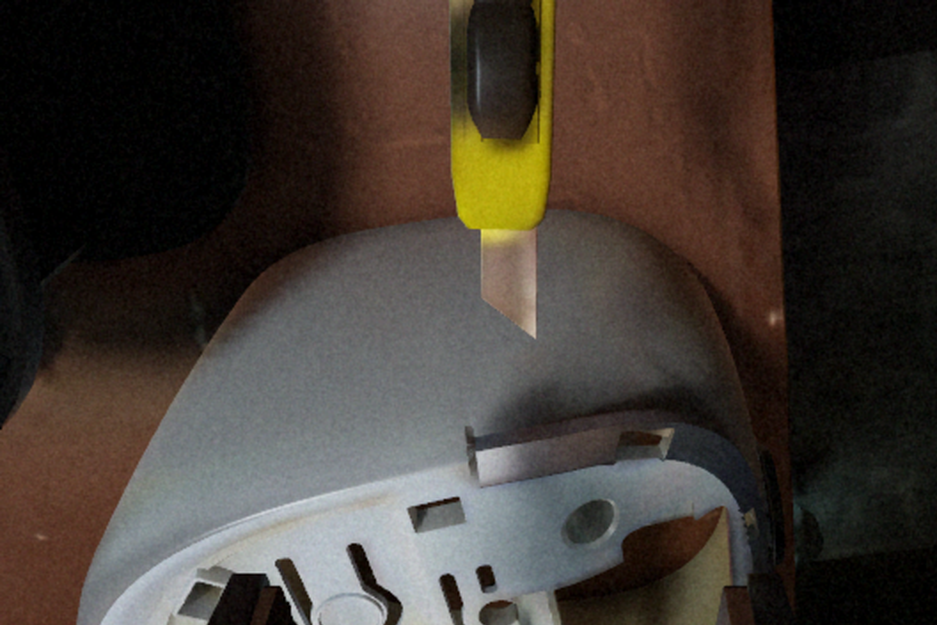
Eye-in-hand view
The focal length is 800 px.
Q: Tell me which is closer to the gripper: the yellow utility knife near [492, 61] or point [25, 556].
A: The yellow utility knife near [492, 61].
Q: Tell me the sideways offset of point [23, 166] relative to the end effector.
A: Left: 6.9 in.
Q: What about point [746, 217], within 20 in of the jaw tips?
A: Yes.
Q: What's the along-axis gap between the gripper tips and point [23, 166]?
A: 7.2 in.
